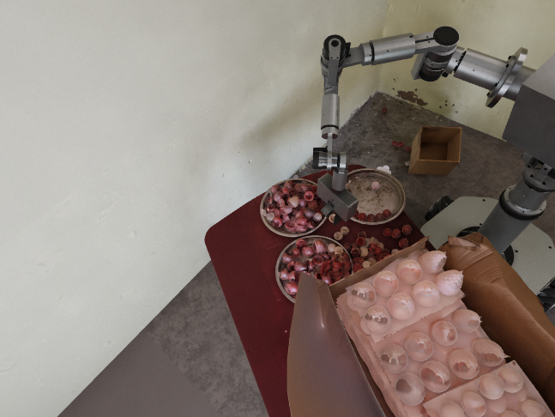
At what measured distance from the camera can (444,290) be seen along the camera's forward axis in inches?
35.05

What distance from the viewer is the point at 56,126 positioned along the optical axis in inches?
41.11

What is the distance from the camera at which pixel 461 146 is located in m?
2.309

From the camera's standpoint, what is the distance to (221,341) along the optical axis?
1788mm

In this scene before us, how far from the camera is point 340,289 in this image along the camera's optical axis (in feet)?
3.175

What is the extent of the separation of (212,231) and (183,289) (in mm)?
817

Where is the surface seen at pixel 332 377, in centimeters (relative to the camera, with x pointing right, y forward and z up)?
(12.4, 76.1, -38.2)

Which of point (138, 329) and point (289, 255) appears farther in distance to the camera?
point (138, 329)

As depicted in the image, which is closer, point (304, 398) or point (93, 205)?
point (304, 398)

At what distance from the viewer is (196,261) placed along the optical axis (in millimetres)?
1962

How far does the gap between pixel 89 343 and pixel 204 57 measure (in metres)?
1.390

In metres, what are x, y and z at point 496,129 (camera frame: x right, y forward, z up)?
(1.486, 2.271, 0.537)

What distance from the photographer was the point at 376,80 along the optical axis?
2.628 metres

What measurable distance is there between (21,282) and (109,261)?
315 mm

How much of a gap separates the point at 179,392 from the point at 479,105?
2488mm

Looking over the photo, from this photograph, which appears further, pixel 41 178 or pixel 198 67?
pixel 198 67

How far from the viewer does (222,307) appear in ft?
6.206
